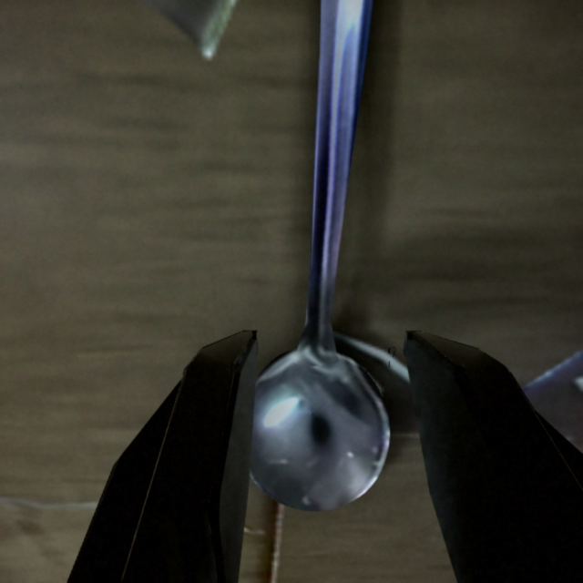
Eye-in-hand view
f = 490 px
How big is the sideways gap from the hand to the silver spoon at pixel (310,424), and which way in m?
Left: 0.003 m.
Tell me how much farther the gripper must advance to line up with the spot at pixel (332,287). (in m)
0.015 m.
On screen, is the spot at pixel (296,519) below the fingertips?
Yes.
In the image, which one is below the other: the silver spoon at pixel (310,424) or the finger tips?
The silver spoon at pixel (310,424).
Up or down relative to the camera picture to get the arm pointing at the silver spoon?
Down.
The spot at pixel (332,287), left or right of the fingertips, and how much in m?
Right: 0.001 m.
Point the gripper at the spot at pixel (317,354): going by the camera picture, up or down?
Down.
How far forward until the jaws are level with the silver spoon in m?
0.024 m.
